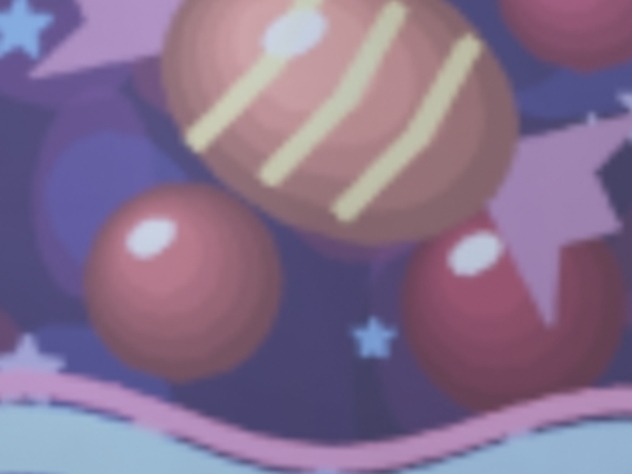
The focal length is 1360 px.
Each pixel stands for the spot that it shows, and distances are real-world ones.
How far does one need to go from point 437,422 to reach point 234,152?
0.024m

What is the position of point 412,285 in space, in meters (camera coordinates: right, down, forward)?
(0.007, 0.004, 0.099)

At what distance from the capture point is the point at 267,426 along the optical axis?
0.321 feet

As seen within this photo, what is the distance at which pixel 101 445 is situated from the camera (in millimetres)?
98

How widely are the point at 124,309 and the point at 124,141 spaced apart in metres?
0.012

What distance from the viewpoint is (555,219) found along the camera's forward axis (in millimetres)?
99

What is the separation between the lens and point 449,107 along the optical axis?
0.099 m

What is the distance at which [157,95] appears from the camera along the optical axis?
9.9 cm

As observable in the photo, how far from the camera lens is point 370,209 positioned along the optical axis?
0.099 m

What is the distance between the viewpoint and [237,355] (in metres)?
0.098

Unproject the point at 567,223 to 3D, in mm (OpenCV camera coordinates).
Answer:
(18, -1, 99)

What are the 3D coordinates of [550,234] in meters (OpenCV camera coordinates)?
(0.017, 0.000, 0.099)

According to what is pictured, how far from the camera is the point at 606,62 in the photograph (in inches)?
3.92

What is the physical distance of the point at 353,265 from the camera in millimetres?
99
